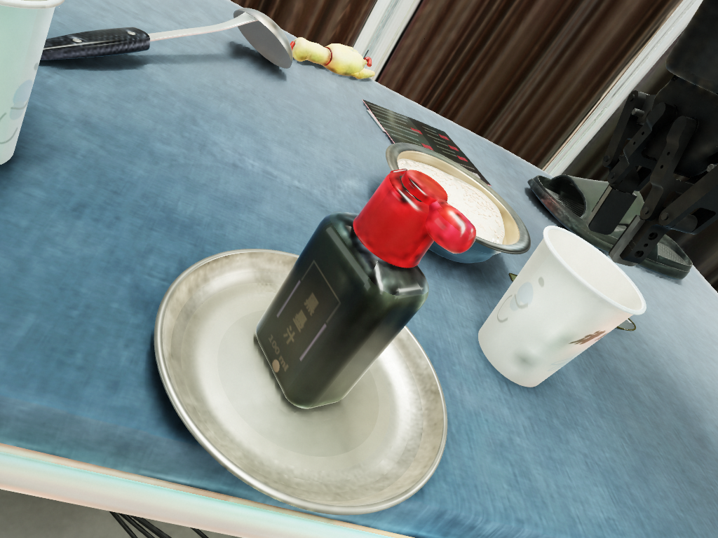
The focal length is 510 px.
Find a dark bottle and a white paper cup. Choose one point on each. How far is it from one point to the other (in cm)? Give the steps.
Dark bottle: pixel (309, 316), depth ≈ 20.1 cm
White paper cup: pixel (566, 279), depth ≈ 27.8 cm
Gap across the image ≈ 13.3 cm
Depth gap = 27.8 − 20.1 = 7.7 cm
Total distance = √(gap across the image² + depth gap²) = √(13.3² + 7.7²) = 15.4 cm
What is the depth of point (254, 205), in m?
0.32
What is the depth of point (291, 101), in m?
0.48
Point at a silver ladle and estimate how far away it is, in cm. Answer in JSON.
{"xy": [273, 38], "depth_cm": 51.8}
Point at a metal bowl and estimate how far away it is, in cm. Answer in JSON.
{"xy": [482, 248], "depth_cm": 37.4}
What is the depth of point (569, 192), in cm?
69.8
